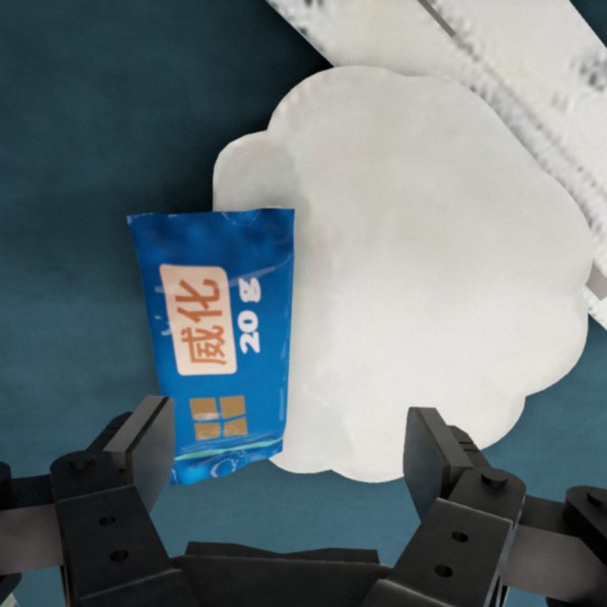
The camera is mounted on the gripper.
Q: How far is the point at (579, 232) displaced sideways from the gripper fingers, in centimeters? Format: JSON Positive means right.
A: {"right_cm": 10.0}
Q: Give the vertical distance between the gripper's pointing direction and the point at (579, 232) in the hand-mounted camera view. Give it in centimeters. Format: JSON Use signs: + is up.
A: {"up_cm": 5.4}
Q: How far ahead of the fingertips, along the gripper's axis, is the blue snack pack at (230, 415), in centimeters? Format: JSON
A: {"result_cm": 5.2}
